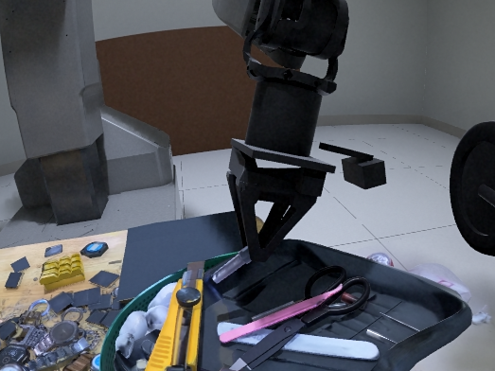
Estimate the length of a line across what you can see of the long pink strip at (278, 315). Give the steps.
Physical span ≈ 12.5 cm
Edge pixels: (219, 340), (340, 290)
Span in pixels = √((340 − 219)² + (340 − 290)²) = 131 px
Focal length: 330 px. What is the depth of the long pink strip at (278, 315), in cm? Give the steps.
Depth = focal length × physical span / span in pixels = 330 × 12.5 / 131 = 31.5 cm
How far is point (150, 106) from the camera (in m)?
1.79
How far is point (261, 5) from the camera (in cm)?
22.7
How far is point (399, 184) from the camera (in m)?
1.46
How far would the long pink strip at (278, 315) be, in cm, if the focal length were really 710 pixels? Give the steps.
Depth = focal length × physical span / span in pixels = 710 × 12.5 / 131 = 67.7 cm
